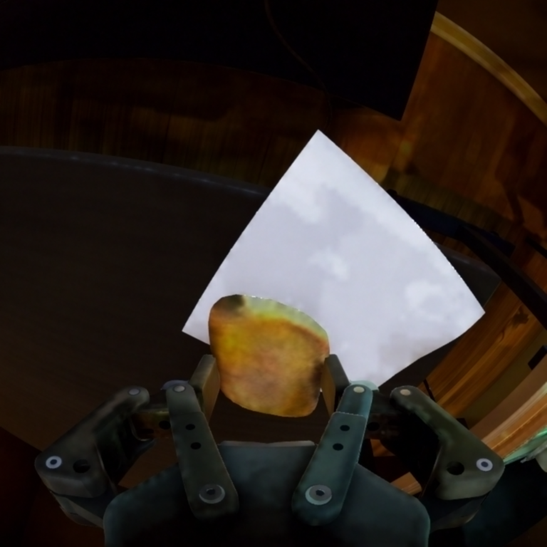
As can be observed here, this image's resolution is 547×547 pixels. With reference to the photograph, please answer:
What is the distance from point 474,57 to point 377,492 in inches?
44.67

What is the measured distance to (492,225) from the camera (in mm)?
902

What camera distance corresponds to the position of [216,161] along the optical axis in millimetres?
828

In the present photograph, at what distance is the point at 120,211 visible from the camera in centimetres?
15.2

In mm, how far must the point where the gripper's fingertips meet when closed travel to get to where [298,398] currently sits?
31

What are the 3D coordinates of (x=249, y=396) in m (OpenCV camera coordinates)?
(-0.014, 0.075, 0.157)

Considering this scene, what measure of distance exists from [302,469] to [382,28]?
49.9cm

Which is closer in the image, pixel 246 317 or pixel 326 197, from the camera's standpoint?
pixel 246 317

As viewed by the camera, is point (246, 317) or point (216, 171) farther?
point (216, 171)

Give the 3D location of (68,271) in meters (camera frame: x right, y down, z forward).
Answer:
(-0.161, -0.001, 0.177)

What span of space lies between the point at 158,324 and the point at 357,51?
0.437m

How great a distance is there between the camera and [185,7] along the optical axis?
0.266 m

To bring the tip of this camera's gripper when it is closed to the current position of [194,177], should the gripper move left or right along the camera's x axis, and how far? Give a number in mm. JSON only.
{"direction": "left", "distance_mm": 43}

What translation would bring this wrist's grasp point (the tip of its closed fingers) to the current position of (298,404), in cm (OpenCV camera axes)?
(1.8, 3.1, 1.2)

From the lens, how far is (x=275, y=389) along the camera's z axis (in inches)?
6.03

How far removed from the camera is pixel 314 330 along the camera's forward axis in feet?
0.418

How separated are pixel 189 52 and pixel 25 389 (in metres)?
0.599

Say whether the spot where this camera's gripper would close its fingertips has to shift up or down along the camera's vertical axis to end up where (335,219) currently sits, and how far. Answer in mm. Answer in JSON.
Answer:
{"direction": "up", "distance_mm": 83}

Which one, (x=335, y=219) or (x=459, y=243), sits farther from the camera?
(x=459, y=243)

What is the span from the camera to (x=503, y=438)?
0.276m

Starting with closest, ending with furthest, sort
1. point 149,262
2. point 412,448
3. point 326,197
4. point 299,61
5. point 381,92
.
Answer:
point 412,448 → point 326,197 → point 149,262 → point 299,61 → point 381,92

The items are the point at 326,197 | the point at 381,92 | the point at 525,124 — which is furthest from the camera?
the point at 525,124

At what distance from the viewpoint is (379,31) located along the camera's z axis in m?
0.283

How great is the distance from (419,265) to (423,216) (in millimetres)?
720

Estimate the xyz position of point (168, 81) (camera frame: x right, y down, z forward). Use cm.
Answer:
(-32.7, -59.7, 68.0)

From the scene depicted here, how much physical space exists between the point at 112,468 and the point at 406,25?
55.8 centimetres

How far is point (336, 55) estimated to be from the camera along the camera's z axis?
12.30 inches
